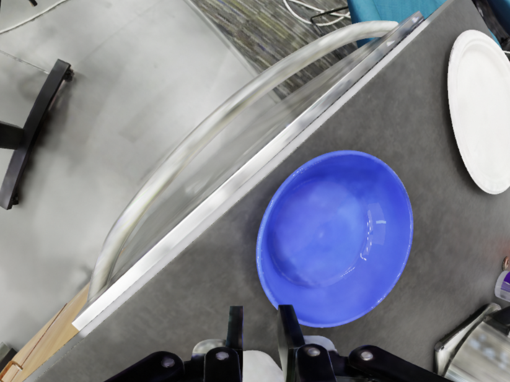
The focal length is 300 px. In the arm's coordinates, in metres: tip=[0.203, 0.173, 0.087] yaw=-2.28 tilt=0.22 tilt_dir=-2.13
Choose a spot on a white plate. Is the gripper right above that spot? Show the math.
White plate: at (502, 143)
Spot straight below the gripper: (226, 260)
Gap right in the image ≈ 0.402 m
Gap up in the image ≈ 0.116 m
Image right, in the arm's axes = (cos(yaw), sin(yaw)) = (cos(-2.28), sin(-2.28)) = (-0.651, -0.759)
Image up, in the arm's axes = (-sin(yaw), cos(yaw)) = (0.759, -0.651)
Move = gap right × image right + gap up × image up = 0.402 × (-0.651, -0.759) + 0.116 × (0.759, -0.651) = (-0.174, -0.381) m
Goal = tip + move = (0.203, 0.173) + (-0.174, -0.381) = (0.029, -0.208) m
Distance to move = √((-0.174)² + (-0.381)²) = 0.419 m
Lined up (within 0.02 m)? 0.419 ≥ 0.02, so no
